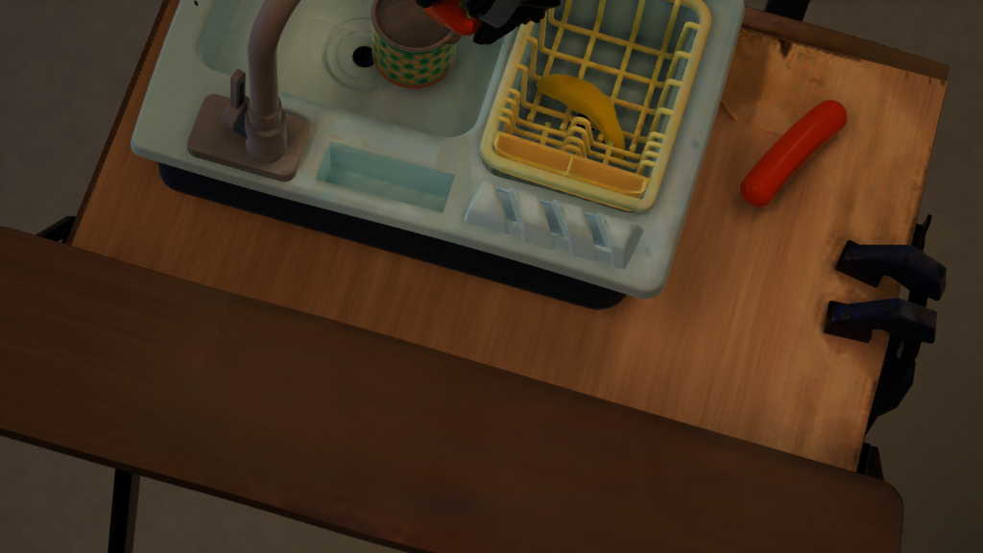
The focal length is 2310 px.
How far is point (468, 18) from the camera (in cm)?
160.6
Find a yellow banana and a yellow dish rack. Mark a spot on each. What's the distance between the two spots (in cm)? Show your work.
Yellow banana: at (596, 106), depth ≈ 167.9 cm
Yellow dish rack: at (515, 151), depth ≈ 165.1 cm
Offset in the image plane ≈ 6.8 cm
Depth offset = 167.9 - 165.1 = 2.8 cm
Straight-line distance = √(offset in the image plane² + depth offset²) = √(6.8² + 2.8²) = 7.4 cm
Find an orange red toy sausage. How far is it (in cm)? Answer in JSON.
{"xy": [820, 118], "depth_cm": 172.3}
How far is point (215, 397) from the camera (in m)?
1.528
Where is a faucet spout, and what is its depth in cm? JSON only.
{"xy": [268, 119], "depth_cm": 155.5}
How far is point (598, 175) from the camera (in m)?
1.643
